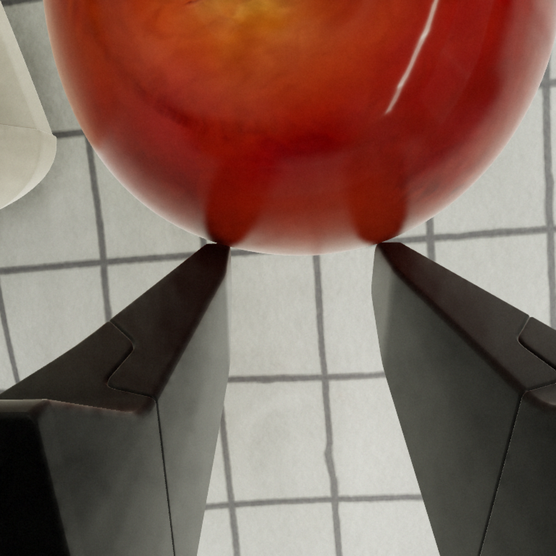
Seen from the camera, of pixel 68,279 and pixel 52,377 the further one is pixel 68,279.
From the look of it, pixel 535,447 is 5.8 centimeters from the camera.
Of pixel 198,406 and pixel 322,347, nearest the camera position is pixel 198,406.
The 3D distance between pixel 52,377 and pixel 292,265 comes to 16.5 centimeters.
The z-distance from the camera to pixel 292,265 is 22.4 centimeters.
Looking through the camera, pixel 255,295 is about 22.6 centimeters away.
